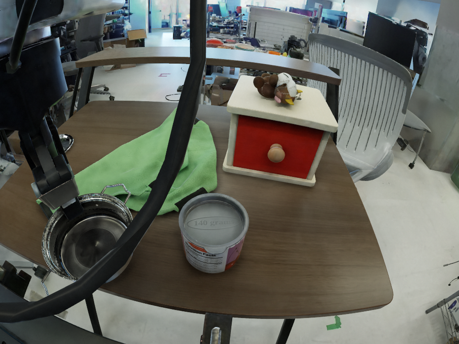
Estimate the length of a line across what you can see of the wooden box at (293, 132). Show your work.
Real span ≈ 13.4 cm
Opposite edges: (230, 122), (328, 139)
Span in pixels = √((328 - 230)² + (139 - 122)²) = 99 px
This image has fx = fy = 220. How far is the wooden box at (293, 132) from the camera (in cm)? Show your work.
Depth = focal length × real span / span in pixels = 220 × 13.4 / 99 = 29.8 cm
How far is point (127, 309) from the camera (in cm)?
72.5
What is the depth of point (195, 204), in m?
0.224
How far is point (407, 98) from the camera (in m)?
0.523
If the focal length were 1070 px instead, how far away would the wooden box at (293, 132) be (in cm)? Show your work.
Depth = focal length × real span / span in pixels = 1070 × 13.4 / 99 = 144.8 cm
